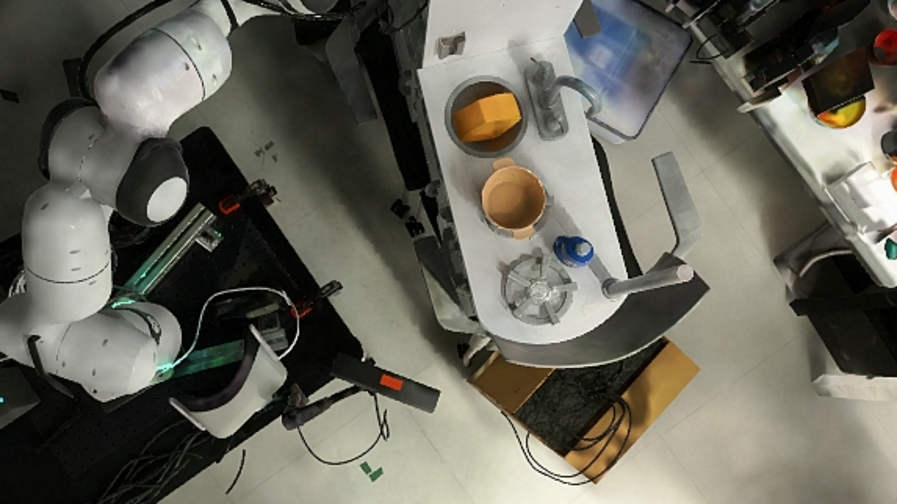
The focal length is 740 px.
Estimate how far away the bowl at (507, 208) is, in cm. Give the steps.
Physical size ≈ 11.9 cm
Opposite edges: (500, 228), (526, 169)
Size in the image = sqrt((526 - 500)^2 + (228 - 169)^2) = 64 px
Depth = focal length * physical size / size in the image = 740 * 11.9 / 64 = 137.6 cm
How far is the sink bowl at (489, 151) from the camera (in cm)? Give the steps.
Physical size ≈ 16.5 cm
Opposite edges: (444, 116), (528, 116)
Size in the image = 528 - 444 = 84 px
Depth = focal length * physical size / size in the image = 740 * 16.5 / 84 = 145.4 cm
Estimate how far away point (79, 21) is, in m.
2.312
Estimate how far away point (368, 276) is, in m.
2.316
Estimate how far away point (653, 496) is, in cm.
232.5
